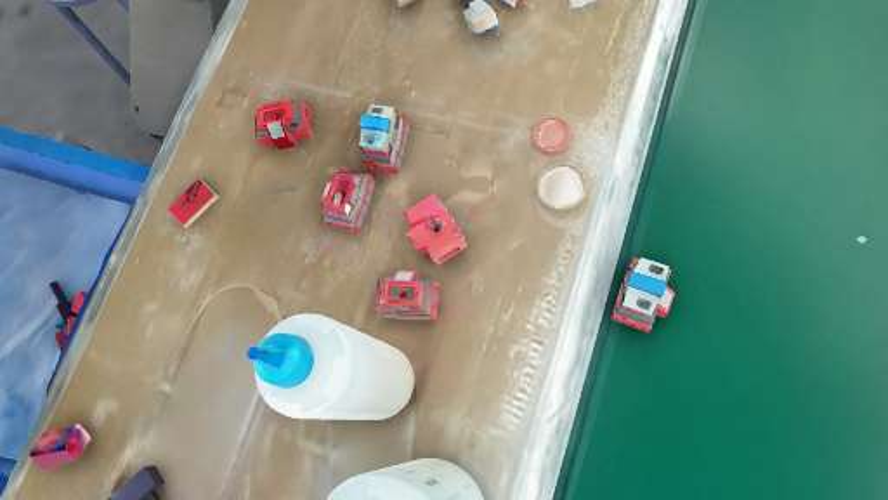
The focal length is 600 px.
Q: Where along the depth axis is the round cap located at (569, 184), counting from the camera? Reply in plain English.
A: The camera is 487 mm from the round cap located at (569, 184).
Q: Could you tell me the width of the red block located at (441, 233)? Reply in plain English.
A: Roughly 37 mm.
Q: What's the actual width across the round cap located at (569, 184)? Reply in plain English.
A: Maybe 40 mm.
